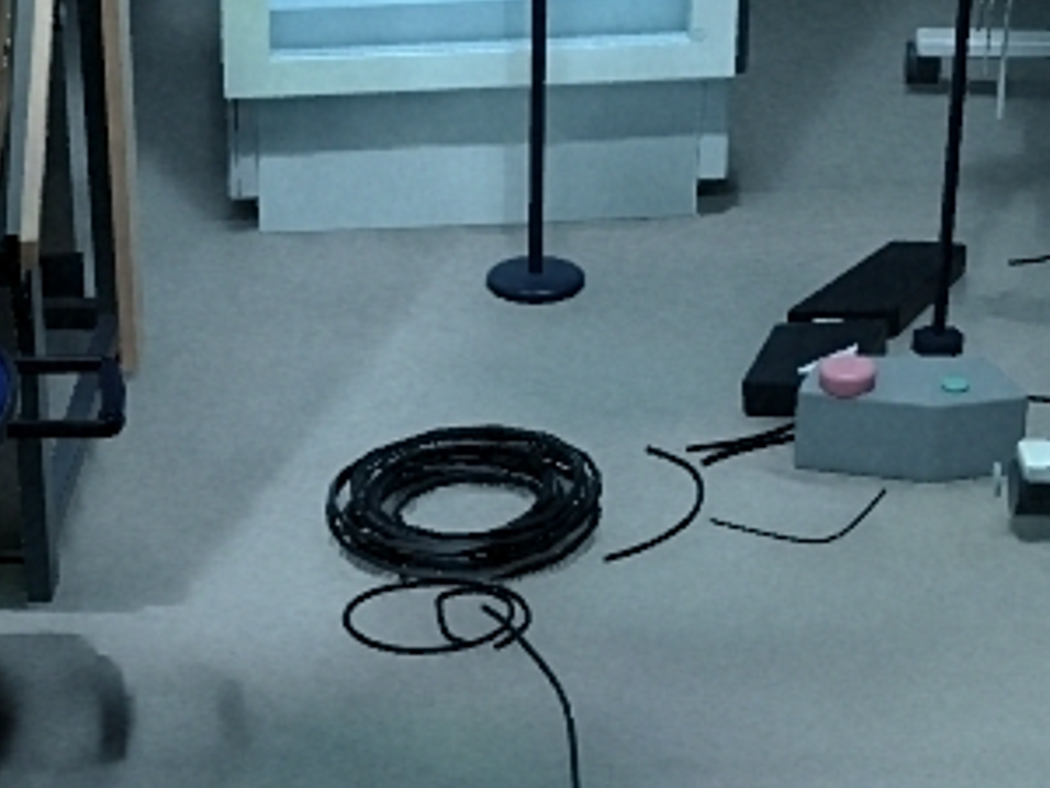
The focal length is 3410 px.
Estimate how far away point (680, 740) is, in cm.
309.6
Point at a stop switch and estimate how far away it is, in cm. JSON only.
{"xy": [964, 443], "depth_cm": 351.0}
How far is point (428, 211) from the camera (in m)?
4.186
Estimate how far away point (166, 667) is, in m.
3.260
